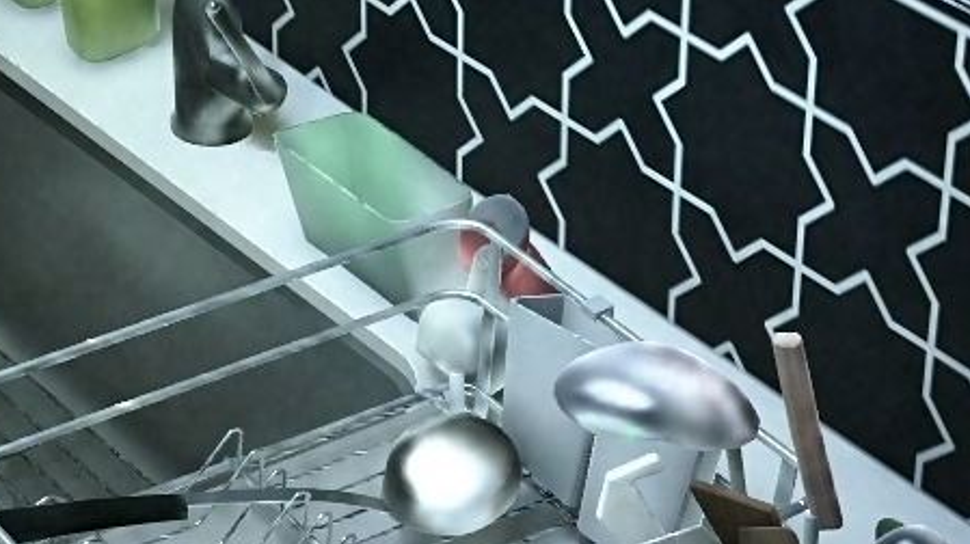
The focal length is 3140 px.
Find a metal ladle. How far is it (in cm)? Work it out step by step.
Position in the image: (657, 391)
Endpoints: (570, 363), (753, 439)
Apparent span = sqrt((753 - 570)^2 + (439 - 363)^2) = 198 px
Actual span ≈ 8.8 cm
Depth = focal length * actual span / apparent span = 3140 * 8.8 / 198 = 139.6 cm
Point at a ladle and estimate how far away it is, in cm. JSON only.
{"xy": [465, 488], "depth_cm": 172.8}
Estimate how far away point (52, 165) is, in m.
2.227
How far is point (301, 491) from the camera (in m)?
1.717
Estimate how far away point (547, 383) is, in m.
1.736
